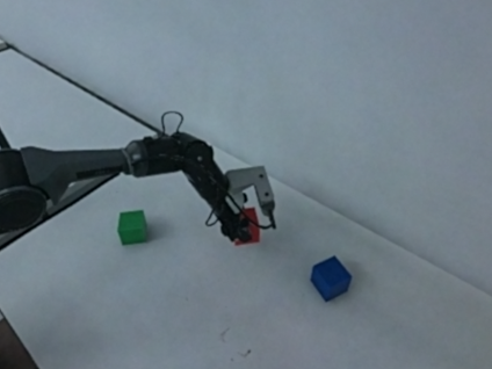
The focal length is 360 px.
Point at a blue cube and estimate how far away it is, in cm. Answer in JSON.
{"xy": [327, 280], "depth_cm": 63.8}
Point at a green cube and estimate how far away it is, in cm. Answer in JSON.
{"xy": [136, 226], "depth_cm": 74.4}
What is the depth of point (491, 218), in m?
0.586
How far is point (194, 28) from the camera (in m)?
0.835
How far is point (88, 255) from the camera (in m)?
0.751
